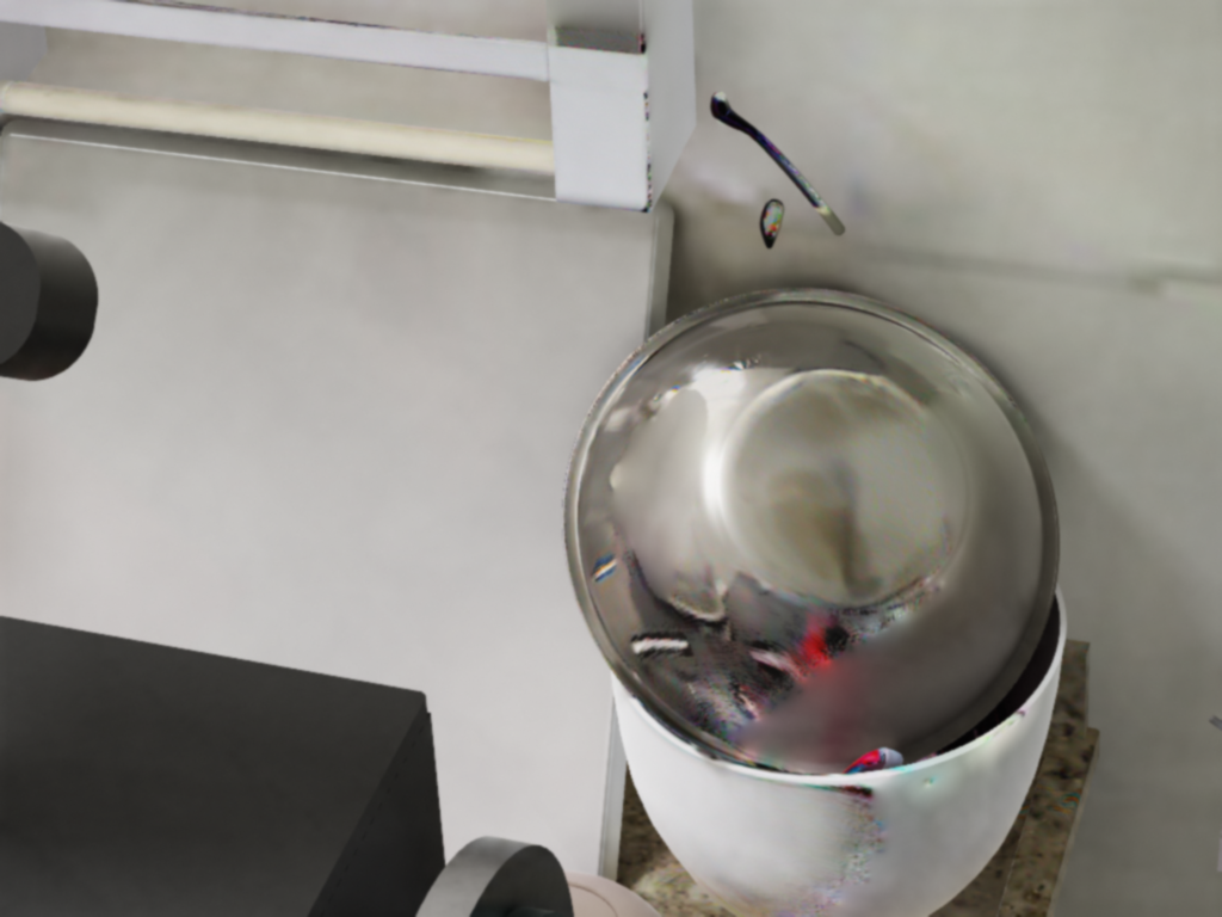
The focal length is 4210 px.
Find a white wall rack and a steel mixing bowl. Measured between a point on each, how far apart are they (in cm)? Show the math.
White wall rack: at (624, 67), depth ≈ 194.5 cm
Steel mixing bowl: at (893, 531), depth ≈ 197.3 cm
Difference in the image plane ≈ 24.9 cm
Depth difference = 197.3 − 194.5 = 2.8 cm
Total distance = √(difference in the image plane² + depth difference²) = √(24.9² + 2.8²) = 25.1 cm
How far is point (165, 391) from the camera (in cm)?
216.8
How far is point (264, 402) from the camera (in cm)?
215.5
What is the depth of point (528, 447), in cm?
211.9
